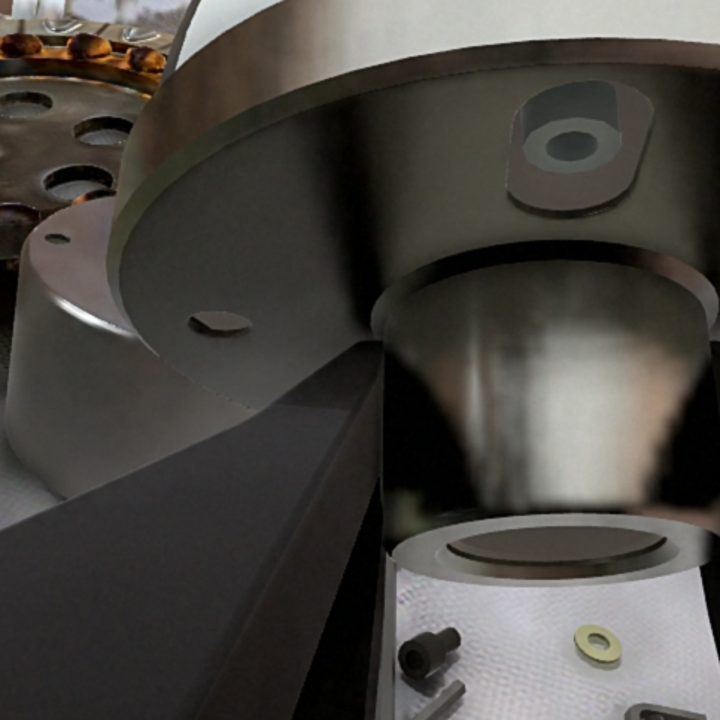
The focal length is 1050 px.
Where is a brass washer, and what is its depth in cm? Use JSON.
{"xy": [610, 637], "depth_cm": 22.4}
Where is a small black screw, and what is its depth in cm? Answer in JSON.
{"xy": [416, 661], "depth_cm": 20.1}
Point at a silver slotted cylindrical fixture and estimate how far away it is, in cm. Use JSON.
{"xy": [553, 388], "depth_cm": 8.2}
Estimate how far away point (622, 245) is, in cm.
8.7
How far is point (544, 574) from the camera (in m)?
0.10
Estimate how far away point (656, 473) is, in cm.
8.0
